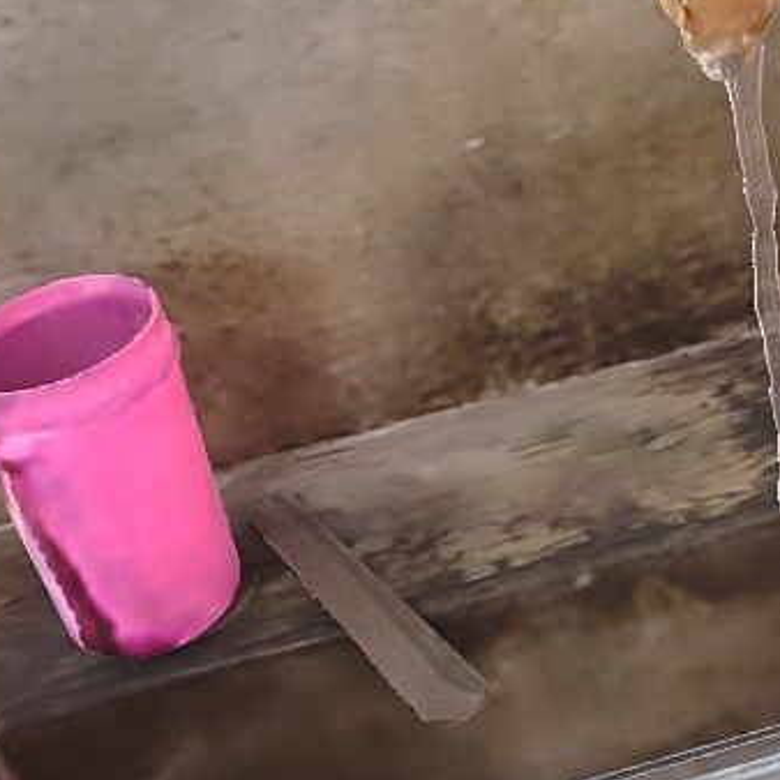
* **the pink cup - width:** 81 millimetres
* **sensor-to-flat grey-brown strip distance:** 632 millimetres
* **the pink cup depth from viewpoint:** 558 millimetres
